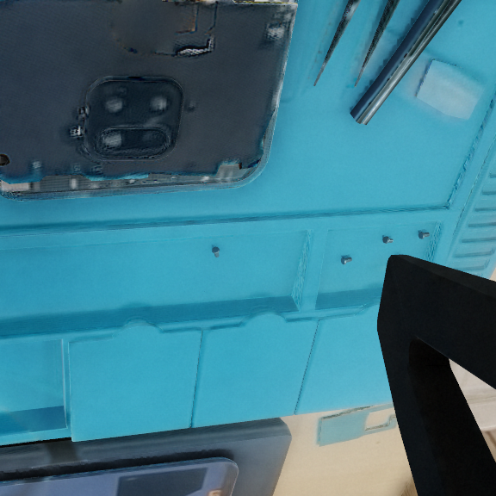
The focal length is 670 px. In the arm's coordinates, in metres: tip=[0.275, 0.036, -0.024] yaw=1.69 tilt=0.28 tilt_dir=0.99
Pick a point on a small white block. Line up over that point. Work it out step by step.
Small white block: at (458, 98)
Spot straight below the gripper: (94, 114)
Gap right in the image ≈ 0.102 m
Gap up in the image ≈ -0.013 m (as if seen from straight overhead; perspective puts the point's pixel above the landing spot)
Image right, in the arm's axes = (cos(yaw), sin(yaw)) = (cos(1.69), sin(1.69)) = (-0.119, 0.993)
Image up, in the arm's axes = (-sin(yaw), cos(yaw)) = (-0.993, -0.119)
Move = gap right × image right + gap up × image up = 0.102 × (-0.119, 0.993) + (-0.013) × (-0.993, -0.119) = (0.001, 0.103) m
New position = tip + move = (0.275, 0.036) + (0.001, 0.103) = (0.276, 0.139) m
Distance to move = √(0.001² + 0.103²) = 0.103 m
Lined up before the move (within 0.02 m)? 0.103 ≥ 0.02, so no
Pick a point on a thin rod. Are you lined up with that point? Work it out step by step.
Thin rod: at (381, 93)
Spot straight below the gripper: (94, 114)
Gap right in the image ≈ 0.076 m
Gap up in the image ≈ -0.006 m (as if seen from straight overhead; perspective puts the point's pixel above the landing spot)
Image right, in the arm's axes = (cos(yaw), sin(yaw)) = (cos(1.69), sin(1.69)) = (-0.119, 0.993)
Image up, in the arm's axes = (-sin(yaw), cos(yaw)) = (-0.993, -0.119)
Move = gap right × image right + gap up × image up = 0.076 × (-0.119, 0.993) + (-0.006) × (-0.993, -0.119) = (-0.003, 0.076) m
New position = tip + move = (0.275, 0.036) + (-0.003, 0.076) = (0.272, 0.112) m
Distance to move = √((-0.003)² + 0.076²) = 0.076 m
Lined up (within 0.02 m)? 0.076 ≥ 0.02, so no
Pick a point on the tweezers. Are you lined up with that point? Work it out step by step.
Tweezers: at (343, 26)
Spot straight below the gripper: (94, 114)
Gap right in the image ≈ 0.063 m
Gap up in the image ≈ 0.012 m
Image right, in the arm's axes = (cos(yaw), sin(yaw)) = (cos(1.69), sin(1.69)) = (-0.119, 0.993)
Image up, in the arm's axes = (-sin(yaw), cos(yaw)) = (-0.993, -0.119)
Move = gap right × image right + gap up × image up = 0.063 × (-0.119, 0.993) + 0.012 × (-0.993, -0.119) = (-0.019, 0.061) m
New position = tip + move = (0.275, 0.036) + (-0.019, 0.061) = (0.256, 0.097) m
Distance to move = √((-0.019)² + 0.061²) = 0.064 m
Lined up (within 0.02 m)? 0.064 ≥ 0.02, so no
